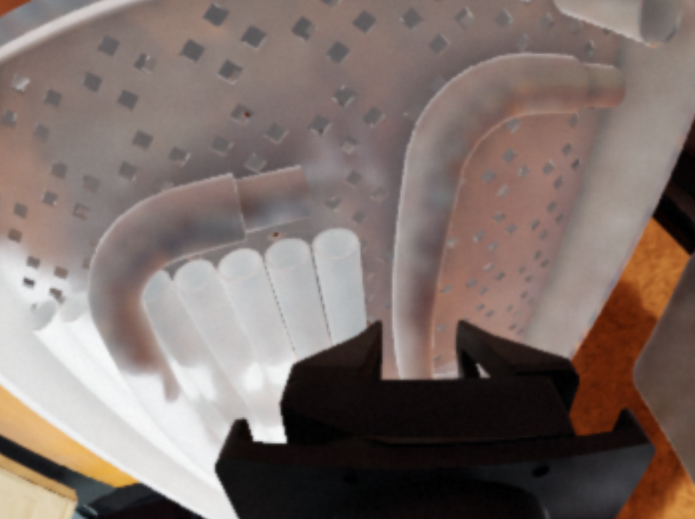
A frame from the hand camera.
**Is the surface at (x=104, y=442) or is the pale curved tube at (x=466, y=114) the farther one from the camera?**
surface at (x=104, y=442)

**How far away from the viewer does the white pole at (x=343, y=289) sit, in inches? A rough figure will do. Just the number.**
6

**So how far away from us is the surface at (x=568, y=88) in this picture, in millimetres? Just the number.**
109

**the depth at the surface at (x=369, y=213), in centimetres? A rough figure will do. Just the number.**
15

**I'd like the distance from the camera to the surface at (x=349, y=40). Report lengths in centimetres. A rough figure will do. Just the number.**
11

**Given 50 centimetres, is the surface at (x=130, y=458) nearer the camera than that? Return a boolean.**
true

